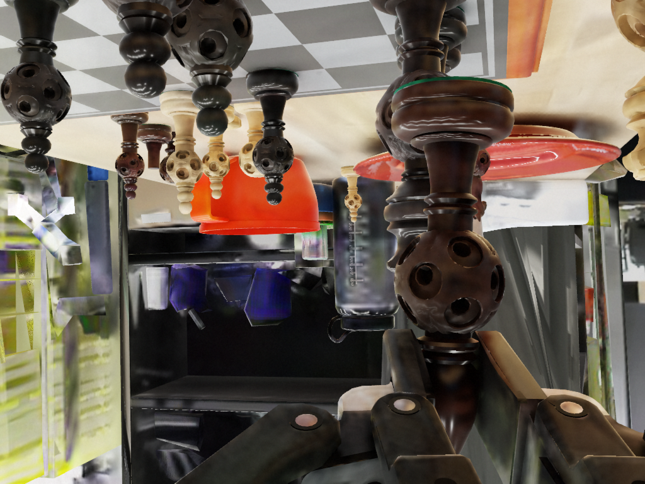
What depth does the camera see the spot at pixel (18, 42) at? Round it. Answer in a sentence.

The range from the camera to the spot at pixel (18, 42) is 0.22 m.

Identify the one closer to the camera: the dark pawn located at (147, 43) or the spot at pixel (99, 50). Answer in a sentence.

Comparing the dark pawn located at (147, 43) with the spot at pixel (99, 50), the nearer to the camera is the dark pawn located at (147, 43).

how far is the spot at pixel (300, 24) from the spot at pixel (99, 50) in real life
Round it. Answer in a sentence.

From the spot at pixel (99, 50) to the spot at pixel (300, 24) it is 0.10 m.

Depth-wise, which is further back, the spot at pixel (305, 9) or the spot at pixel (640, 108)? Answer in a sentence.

Between the spot at pixel (305, 9) and the spot at pixel (640, 108), the greater distance from the camera belongs to the spot at pixel (305, 9).

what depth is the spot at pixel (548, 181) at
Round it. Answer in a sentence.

The camera sees the spot at pixel (548, 181) at a depth of 1.01 m.

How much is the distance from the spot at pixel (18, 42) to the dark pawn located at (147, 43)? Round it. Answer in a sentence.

The 3D distance between the spot at pixel (18, 42) and the dark pawn located at (147, 43) comes to 0.12 m.

